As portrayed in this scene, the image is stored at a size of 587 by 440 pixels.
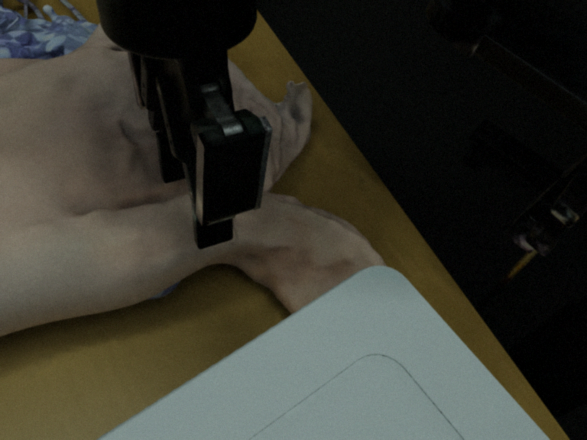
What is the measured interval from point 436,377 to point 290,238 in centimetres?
16.7

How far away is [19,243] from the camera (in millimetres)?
347

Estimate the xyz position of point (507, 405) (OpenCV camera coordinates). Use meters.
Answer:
(0.094, 0.081, 0.268)

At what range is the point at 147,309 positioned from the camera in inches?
17.05

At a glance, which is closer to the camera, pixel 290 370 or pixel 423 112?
pixel 290 370

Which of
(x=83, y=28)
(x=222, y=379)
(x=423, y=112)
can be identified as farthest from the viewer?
(x=423, y=112)

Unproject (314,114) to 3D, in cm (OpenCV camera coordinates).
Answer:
(1.9, -9.7, 56.2)

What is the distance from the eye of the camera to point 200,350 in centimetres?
42.4

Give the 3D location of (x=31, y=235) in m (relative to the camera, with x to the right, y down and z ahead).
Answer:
(-0.150, 0.009, 0.350)

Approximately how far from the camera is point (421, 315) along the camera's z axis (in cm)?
28.5

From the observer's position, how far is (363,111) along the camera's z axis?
1.623 m

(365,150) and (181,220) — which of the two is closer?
(181,220)

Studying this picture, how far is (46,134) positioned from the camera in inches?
15.13

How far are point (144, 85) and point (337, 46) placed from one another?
4.883ft

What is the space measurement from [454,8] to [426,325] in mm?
228

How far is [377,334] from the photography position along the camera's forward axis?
0.904 ft

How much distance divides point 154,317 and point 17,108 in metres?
0.166

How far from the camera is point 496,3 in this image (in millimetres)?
418

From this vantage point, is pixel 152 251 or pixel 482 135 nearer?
pixel 152 251

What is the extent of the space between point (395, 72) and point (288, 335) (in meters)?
1.558

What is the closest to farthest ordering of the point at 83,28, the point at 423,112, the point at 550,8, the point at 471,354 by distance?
the point at 471,354 → the point at 550,8 → the point at 83,28 → the point at 423,112

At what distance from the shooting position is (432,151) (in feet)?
5.213

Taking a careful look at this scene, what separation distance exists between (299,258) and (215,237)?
86 mm
